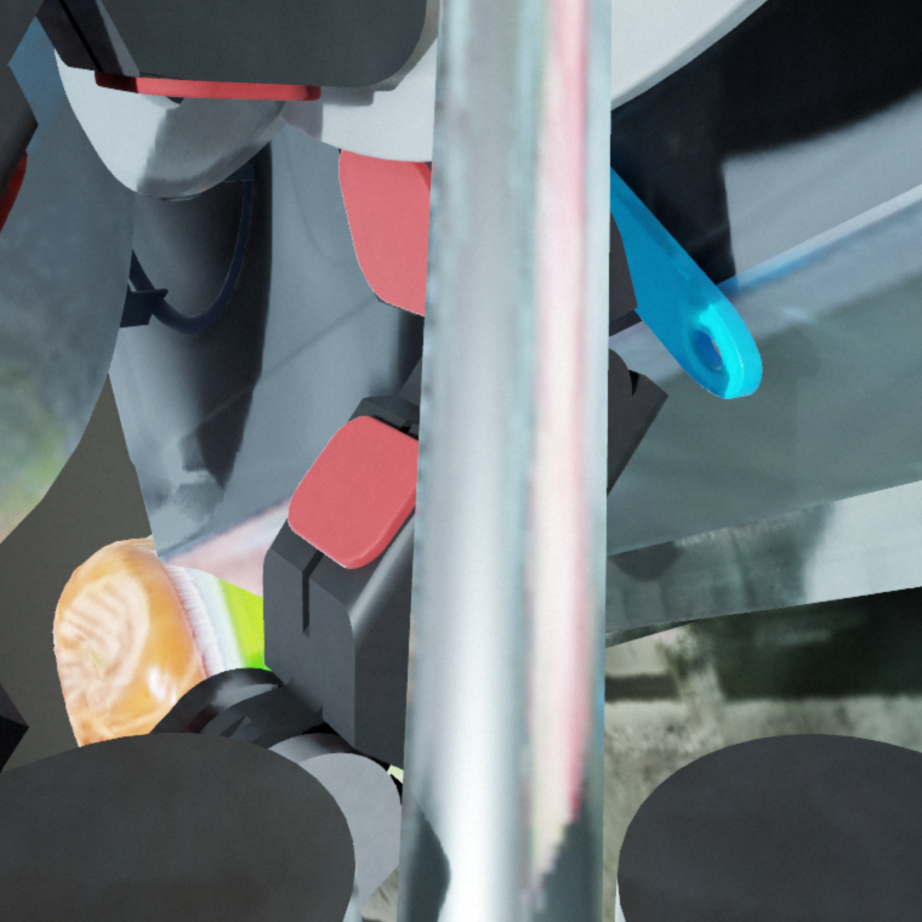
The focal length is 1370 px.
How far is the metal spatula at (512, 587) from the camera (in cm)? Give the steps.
Physical size ~ 1.2 cm
Endpoints: (412, 585), (605, 589)
Apparent size = sqrt((605 - 412)**2 + (589 - 585)**2) = 193 px
Depth = focal length * physical size / apparent size = 1370 * 1.2 / 193 = 8.5 cm
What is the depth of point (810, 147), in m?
0.268
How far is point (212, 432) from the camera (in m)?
0.583
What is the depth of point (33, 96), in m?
0.379
